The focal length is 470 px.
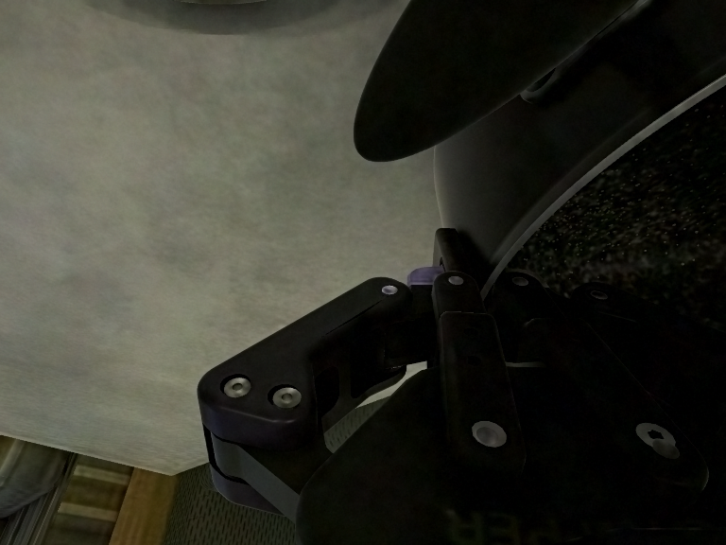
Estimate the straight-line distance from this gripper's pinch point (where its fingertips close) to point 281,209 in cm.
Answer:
14.4

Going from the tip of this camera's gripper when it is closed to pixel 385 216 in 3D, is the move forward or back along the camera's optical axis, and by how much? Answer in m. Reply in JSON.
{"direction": "forward", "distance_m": 0.114}

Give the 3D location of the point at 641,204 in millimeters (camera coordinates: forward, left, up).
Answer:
(256, -153, 37)

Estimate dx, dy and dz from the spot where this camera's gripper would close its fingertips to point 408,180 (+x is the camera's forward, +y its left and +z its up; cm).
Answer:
(9.1, 0.8, 4.4)

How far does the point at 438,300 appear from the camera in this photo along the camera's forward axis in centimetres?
11.6

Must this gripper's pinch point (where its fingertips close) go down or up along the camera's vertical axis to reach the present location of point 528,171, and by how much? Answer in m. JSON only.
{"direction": "up", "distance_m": 0.018}

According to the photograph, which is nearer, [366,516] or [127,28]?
[366,516]

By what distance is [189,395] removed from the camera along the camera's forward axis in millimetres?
507

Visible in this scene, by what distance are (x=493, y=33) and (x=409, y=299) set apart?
6.3 centimetres

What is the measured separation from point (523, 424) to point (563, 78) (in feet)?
0.27

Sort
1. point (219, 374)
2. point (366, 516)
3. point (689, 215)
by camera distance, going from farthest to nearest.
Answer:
point (689, 215) → point (219, 374) → point (366, 516)

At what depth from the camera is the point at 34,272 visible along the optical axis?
34.0 centimetres

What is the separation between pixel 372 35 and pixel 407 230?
4.80 inches

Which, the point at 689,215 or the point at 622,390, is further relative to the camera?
the point at 689,215

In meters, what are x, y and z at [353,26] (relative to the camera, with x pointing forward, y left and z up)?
(0.197, 0.004, 0.104)

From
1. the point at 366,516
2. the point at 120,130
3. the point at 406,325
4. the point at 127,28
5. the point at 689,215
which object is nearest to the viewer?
the point at 366,516

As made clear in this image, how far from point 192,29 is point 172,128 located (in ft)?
0.18

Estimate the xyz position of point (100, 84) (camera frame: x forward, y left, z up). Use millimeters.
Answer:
(222, 125, 89)

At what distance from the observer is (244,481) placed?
0.297 feet

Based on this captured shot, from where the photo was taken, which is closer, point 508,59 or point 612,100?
point 508,59

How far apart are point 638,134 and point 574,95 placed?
25mm

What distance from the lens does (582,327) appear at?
9.8 cm

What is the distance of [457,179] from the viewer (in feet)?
0.53

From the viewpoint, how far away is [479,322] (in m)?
0.10

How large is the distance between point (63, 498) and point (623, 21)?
1149mm

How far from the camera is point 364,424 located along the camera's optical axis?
8.3 centimetres

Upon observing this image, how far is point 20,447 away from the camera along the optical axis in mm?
910
